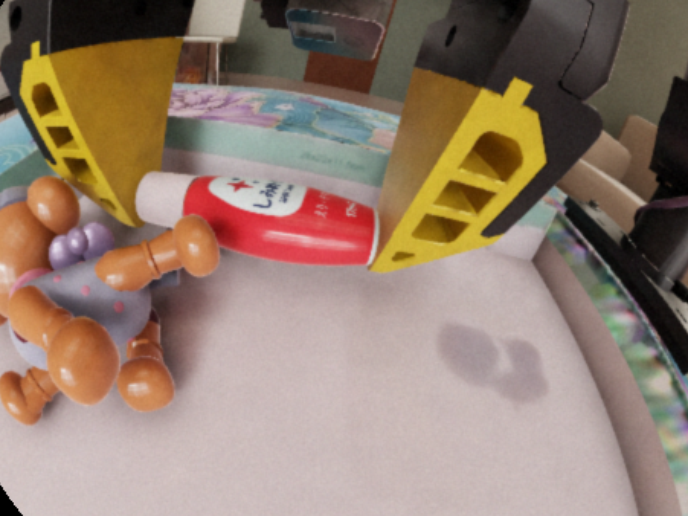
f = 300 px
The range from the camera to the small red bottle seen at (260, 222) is 7.3 centimeters.
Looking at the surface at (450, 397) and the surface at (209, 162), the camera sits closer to the surface at (450, 397).
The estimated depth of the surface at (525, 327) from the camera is 9.9 centimeters.
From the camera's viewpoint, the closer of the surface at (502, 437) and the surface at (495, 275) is the surface at (502, 437).
